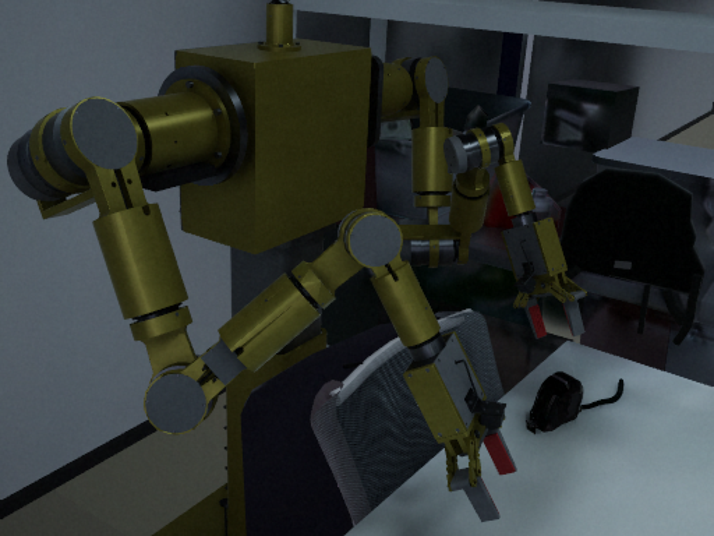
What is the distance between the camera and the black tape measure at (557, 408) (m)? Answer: 1.30 m
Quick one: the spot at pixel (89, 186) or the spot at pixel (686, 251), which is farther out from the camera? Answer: the spot at pixel (686, 251)
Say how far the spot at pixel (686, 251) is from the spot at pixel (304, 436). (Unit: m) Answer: 1.19 m
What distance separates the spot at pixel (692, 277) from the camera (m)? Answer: 1.94 m
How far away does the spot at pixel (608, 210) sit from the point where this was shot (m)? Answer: 2.00 m
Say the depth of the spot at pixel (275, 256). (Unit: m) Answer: 1.33 m
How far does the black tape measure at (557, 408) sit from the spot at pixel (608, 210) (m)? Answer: 0.85 m
